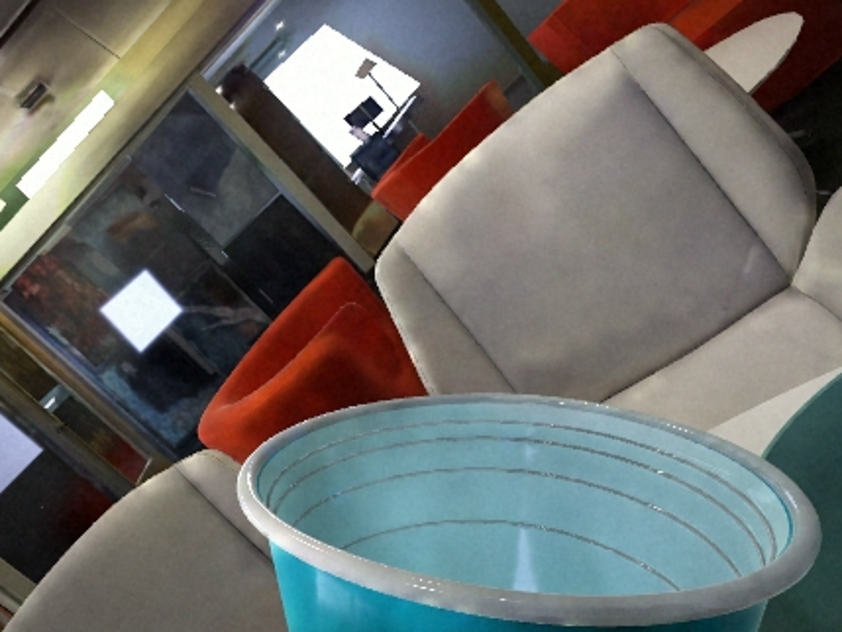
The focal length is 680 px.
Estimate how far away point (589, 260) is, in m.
0.987
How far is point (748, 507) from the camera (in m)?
0.117
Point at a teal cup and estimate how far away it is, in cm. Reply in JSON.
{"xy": [438, 601], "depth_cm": 8.0}
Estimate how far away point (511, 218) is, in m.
1.027
